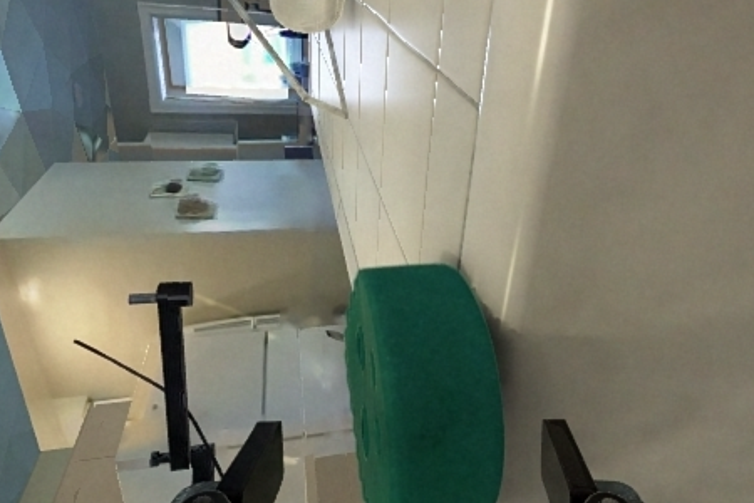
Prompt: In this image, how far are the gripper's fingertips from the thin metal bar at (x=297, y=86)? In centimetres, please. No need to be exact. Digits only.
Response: 43

